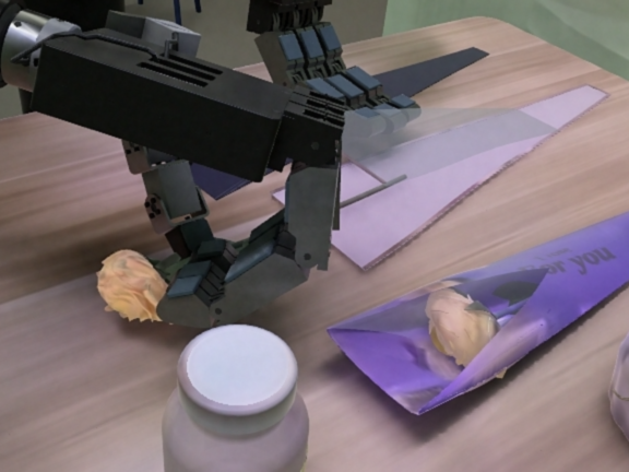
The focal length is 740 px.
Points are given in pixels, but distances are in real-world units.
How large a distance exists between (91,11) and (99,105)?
643 mm

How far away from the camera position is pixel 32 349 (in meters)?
0.455

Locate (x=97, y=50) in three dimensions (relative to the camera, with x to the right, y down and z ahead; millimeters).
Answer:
(-110, -94, 373)

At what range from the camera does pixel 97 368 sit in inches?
17.60

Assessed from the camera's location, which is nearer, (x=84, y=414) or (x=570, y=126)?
(x=84, y=414)

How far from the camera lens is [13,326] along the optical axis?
0.469 metres

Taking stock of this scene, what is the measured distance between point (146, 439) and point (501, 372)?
0.218 m

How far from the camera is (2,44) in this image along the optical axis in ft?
1.263

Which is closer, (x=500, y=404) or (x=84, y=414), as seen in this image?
(x=84, y=414)

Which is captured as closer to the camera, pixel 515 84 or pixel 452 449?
pixel 452 449

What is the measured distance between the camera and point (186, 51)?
0.460 m

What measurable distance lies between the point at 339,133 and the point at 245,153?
0.047m

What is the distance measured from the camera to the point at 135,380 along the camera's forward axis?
1.451 ft

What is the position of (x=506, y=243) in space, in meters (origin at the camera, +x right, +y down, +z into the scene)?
(0.150, 0.006, 0.586)

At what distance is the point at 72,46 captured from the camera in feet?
1.191

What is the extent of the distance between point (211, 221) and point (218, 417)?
303 millimetres

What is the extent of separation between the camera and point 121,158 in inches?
25.04
